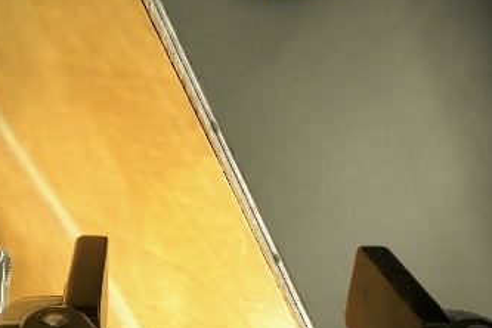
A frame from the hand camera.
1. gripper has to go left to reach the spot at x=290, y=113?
No.
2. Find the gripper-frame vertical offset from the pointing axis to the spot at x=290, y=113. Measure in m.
The gripper should go 0.018 m down.
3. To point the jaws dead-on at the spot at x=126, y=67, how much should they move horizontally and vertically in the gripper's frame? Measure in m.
It's 0.024 m left and 0.041 m up in the gripper's frame.
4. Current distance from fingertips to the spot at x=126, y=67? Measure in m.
Close to 0.082 m.
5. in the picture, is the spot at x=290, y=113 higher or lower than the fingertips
The spot at x=290, y=113 is higher in the picture.
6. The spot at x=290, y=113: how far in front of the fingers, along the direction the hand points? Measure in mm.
Looks like 271 mm.
